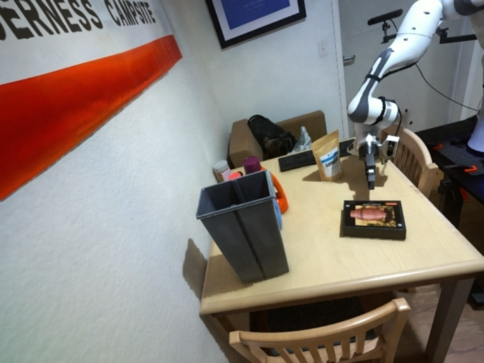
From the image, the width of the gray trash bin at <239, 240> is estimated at 21.0 cm.
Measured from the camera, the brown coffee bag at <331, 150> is 113.8 cm away.
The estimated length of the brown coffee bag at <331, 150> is 22.6 cm.
